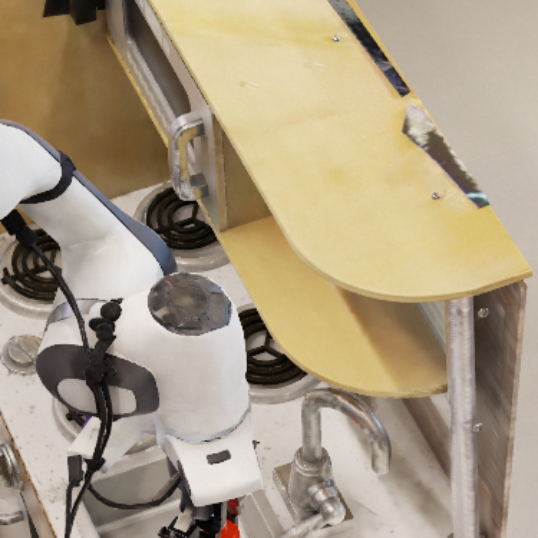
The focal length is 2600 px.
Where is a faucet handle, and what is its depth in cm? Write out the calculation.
Position in the image: (336, 511)
Endpoints: (278, 537), (339, 500)
Size in pixels = sqrt((339 - 278)^2 + (537 - 500)^2) = 71 px
Real size: about 6.9 cm
Distance from the camera = focal length * real size / size in pixels = 2600 * 6.9 / 71 = 252.7 cm
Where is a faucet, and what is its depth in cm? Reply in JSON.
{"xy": [380, 459], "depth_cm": 243.6}
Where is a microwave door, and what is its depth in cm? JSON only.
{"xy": [134, 43], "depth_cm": 263.7}
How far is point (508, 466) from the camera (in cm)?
239.8
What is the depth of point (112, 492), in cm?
264.5
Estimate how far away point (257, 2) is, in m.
2.454
